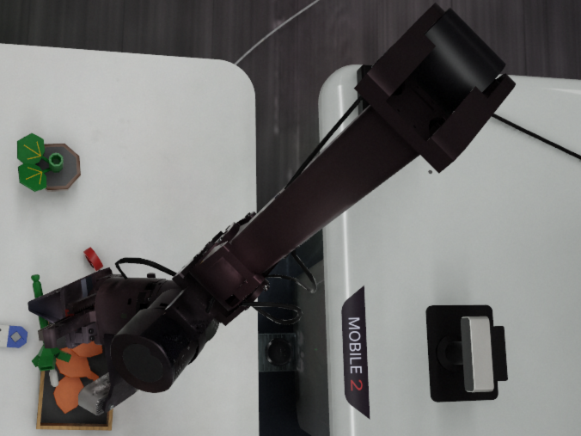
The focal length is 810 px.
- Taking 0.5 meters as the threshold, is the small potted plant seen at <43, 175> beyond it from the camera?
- yep
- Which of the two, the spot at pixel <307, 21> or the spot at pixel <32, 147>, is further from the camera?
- the spot at pixel <307, 21>
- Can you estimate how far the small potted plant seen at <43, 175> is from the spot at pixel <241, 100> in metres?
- Approximately 0.272 meters.
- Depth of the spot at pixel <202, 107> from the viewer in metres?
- Maybe 0.998 meters.
